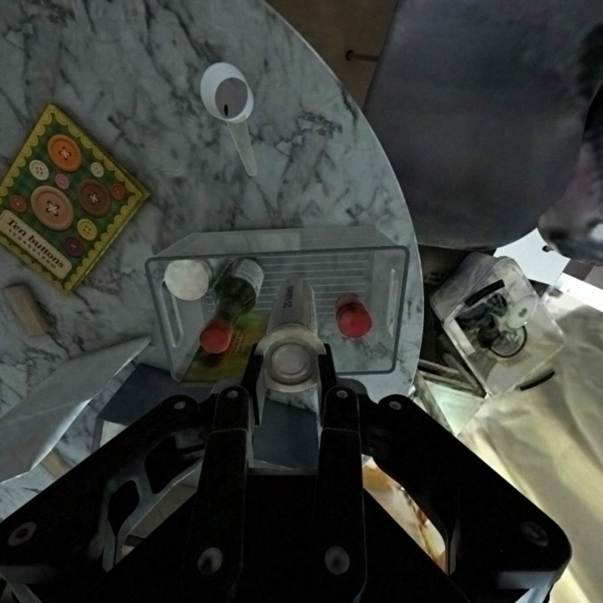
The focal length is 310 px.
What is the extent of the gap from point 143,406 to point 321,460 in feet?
1.36

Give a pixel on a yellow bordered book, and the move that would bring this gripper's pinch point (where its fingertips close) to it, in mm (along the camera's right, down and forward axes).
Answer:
(62,227), offset (-296, -124, 226)

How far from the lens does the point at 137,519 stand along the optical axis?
97 millimetres

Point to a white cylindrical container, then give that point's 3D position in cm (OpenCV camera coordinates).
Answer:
[297,290], at (-0.3, -0.7, 19.6)

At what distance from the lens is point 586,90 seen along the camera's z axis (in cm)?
57.7

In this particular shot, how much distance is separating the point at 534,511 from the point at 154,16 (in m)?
0.47

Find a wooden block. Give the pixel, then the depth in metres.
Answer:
(36, 321), 0.442 metres

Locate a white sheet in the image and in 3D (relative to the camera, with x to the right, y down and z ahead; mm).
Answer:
(25, 442), at (-251, 128, 279)

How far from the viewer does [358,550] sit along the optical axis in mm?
64

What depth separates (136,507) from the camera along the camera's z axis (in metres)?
0.10

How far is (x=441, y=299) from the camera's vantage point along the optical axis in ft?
3.86

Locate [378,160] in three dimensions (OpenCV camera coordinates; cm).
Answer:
(9.3, -17.0, 37.0)

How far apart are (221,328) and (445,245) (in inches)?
24.75

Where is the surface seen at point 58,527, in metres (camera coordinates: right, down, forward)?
(-0.056, 0.052, 0.071)

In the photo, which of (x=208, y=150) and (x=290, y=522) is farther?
(x=208, y=150)

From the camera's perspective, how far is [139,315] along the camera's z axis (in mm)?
455

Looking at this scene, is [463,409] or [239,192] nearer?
[239,192]

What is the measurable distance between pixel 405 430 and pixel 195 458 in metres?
0.08

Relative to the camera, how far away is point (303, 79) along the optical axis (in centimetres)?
33.6

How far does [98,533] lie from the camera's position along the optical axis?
7.3 centimetres

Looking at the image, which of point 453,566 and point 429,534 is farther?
point 429,534
